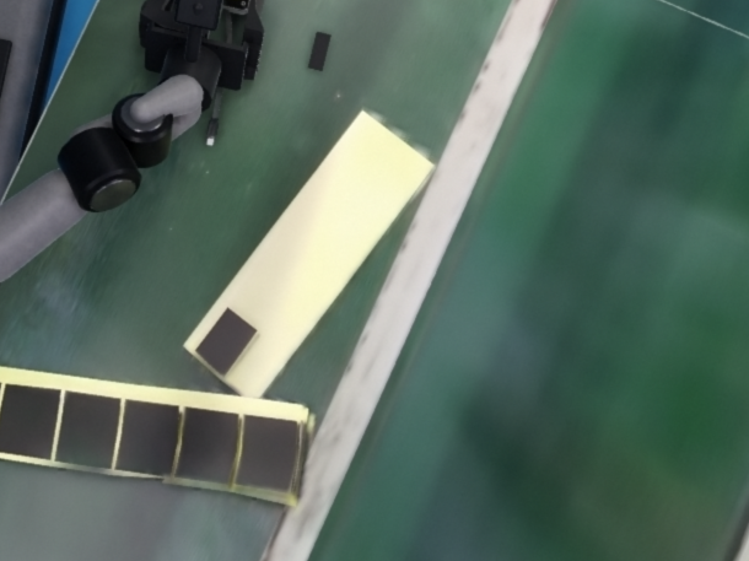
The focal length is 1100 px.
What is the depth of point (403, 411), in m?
1.160
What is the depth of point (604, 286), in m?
1.173
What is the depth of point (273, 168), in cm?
116.4
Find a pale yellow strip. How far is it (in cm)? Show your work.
Position in the image: (189, 421)
Edge pixels: (112, 474), (125, 384)
Apparent size = sqrt((125 - 112)^2 + (474 - 384)^2) = 91 px
True size: about 9.3 cm
Distance from the camera = focal length * true size / apparent size = 1100 * 9.3 / 91 = 112.4 cm
